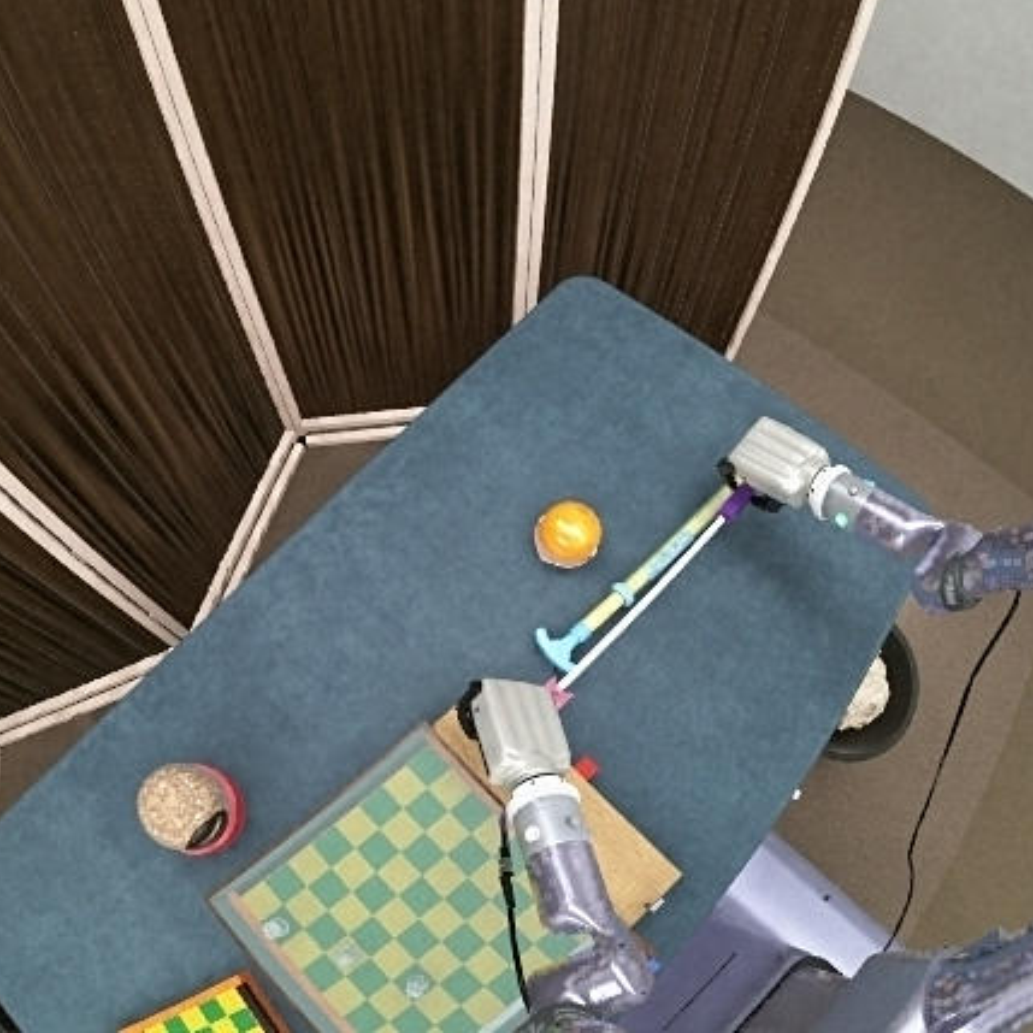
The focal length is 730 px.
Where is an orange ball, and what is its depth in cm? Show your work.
Pixel: (576, 542)
Edges: (539, 530), (601, 530)
Apparent span = 601 - 539 = 62 px
True span ≈ 7.6 cm
Depth = focal length · true span / apparent span = 730 · 7.6 / 62 = 89.5 cm
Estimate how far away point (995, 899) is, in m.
1.128
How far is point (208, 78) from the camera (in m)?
0.949
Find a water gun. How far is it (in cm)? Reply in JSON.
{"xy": [559, 658], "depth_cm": 82.4}
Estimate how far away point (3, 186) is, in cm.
73.0
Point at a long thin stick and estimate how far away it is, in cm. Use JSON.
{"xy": [730, 509], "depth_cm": 83.7}
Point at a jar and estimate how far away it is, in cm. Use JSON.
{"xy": [179, 810], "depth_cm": 67.9}
